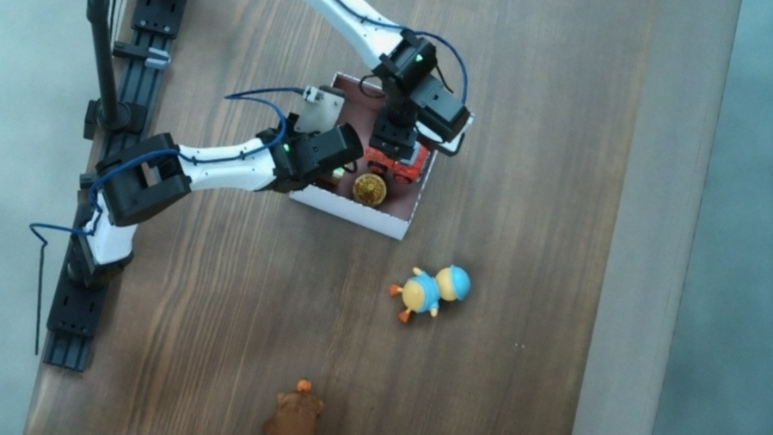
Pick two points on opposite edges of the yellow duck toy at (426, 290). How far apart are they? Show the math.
Actual span ~ 10.1 cm
Edge pixels: (405, 304), (461, 269)
Span in pixels = sqrt((461 - 405)**2 + (304 - 269)**2) = 66 px
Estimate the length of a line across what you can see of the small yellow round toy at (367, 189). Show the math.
Actual span ~ 5.1 cm
Edge pixels: (353, 184), (385, 195)
Span in pixels = sqrt((385 - 353)**2 + (195 - 184)**2) = 34 px
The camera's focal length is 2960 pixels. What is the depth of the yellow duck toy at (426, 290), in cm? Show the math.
Depth = focal length * actual span / span in pixels = 2960 * 10.1 / 66 = 453.0 cm
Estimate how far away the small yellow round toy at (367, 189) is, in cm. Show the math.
Depth = focal length * actual span / span in pixels = 2960 * 5.1 / 34 = 444.0 cm
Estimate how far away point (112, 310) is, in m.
4.48
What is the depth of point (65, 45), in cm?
539.0
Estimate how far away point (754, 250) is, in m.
5.42
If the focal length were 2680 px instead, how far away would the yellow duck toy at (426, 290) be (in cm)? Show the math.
Depth = focal length * actual span / span in pixels = 2680 * 10.1 / 66 = 410.1 cm
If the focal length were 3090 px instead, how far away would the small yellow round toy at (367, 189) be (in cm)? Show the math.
Depth = focal length * actual span / span in pixels = 3090 * 5.1 / 34 = 463.5 cm
